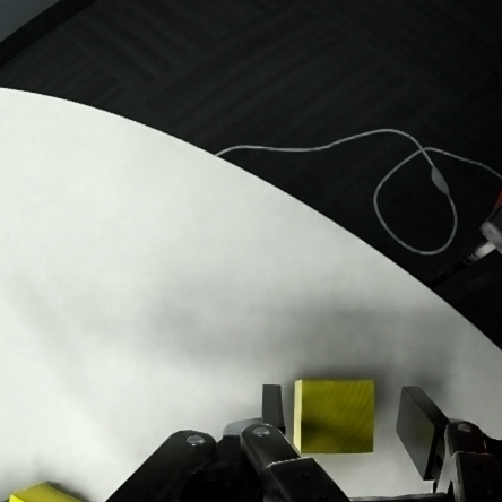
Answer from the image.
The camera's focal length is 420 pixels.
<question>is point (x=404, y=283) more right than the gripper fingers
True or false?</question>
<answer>true</answer>
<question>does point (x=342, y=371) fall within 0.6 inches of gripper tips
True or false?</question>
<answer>false</answer>
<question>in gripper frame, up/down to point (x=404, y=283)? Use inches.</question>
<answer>up 1.7 inches</answer>
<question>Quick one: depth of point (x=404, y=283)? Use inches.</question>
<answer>approximately 8.0 inches</answer>
